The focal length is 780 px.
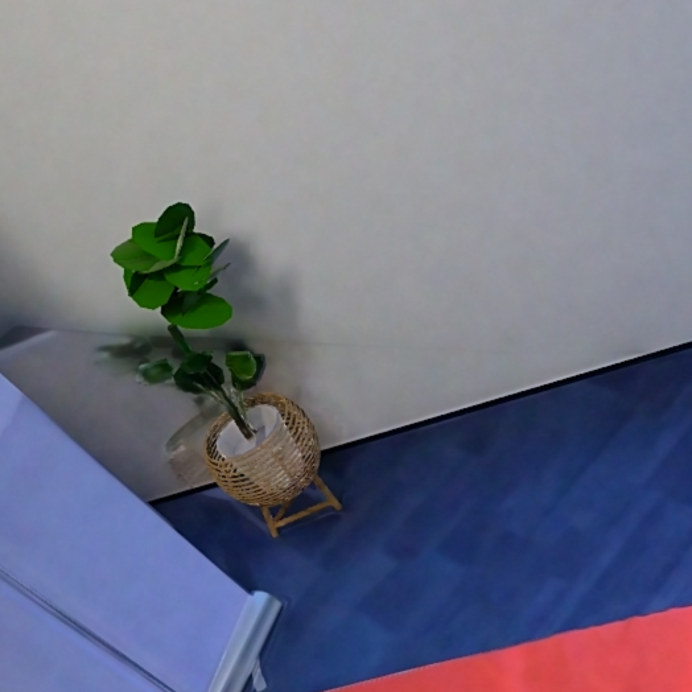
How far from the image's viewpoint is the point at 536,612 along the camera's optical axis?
80.62 inches

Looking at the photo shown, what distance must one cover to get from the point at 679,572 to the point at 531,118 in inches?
51.52

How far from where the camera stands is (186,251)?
7.274ft

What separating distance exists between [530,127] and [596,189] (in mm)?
272

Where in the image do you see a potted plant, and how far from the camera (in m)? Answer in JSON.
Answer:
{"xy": [165, 256], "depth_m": 2.189}

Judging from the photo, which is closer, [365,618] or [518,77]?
[518,77]

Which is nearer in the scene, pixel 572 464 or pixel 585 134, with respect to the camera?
pixel 585 134

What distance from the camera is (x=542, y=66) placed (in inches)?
84.49

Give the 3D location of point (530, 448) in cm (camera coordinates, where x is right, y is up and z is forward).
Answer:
(62.5, -34.4, 257.2)

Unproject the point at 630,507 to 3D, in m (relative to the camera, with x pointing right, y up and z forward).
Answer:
(0.837, -0.470, 2.170)

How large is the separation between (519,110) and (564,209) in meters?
0.325

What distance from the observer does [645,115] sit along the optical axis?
7.124 feet

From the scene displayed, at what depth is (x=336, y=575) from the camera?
2551 millimetres

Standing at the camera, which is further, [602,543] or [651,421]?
[651,421]

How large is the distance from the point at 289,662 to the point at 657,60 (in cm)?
201.0

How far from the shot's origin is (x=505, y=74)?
2.174m

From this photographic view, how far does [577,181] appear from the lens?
230.8 centimetres

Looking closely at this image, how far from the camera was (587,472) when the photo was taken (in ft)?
7.752
